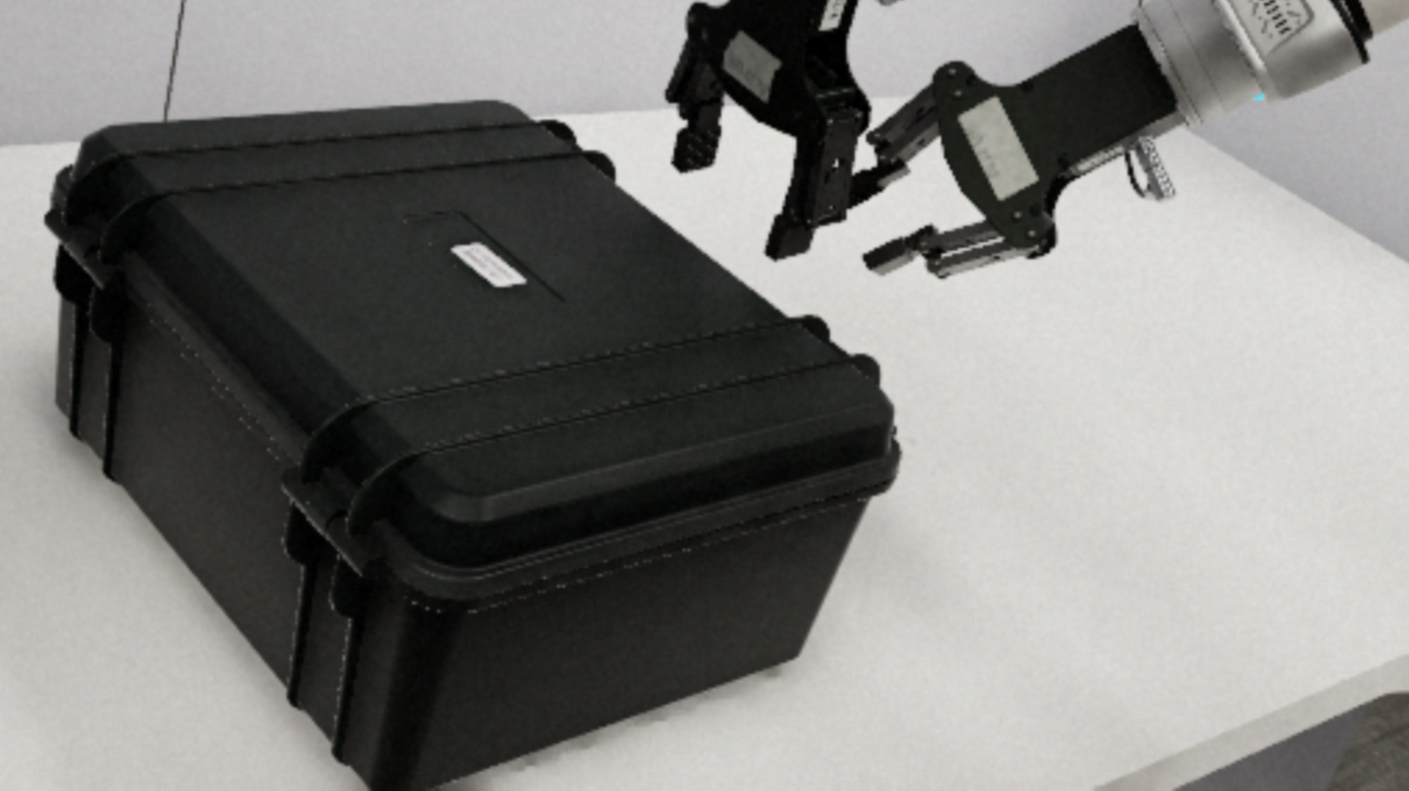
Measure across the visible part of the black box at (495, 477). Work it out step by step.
Physical size ≈ 31.4 cm
Edges: (75, 157), (753, 673)
Size in pixels = √((753 - 75)² + (673 - 157)²) = 852 px
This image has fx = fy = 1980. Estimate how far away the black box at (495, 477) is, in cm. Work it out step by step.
Depth = focal length · physical size / size in pixels = 1980 · 31.4 / 852 = 73.0 cm
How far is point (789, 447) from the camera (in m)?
0.690
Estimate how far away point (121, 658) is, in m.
0.682
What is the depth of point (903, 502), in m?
0.919
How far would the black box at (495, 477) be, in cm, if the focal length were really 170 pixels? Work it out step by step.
Depth = focal length · physical size / size in pixels = 170 · 31.4 / 852 = 6.3 cm
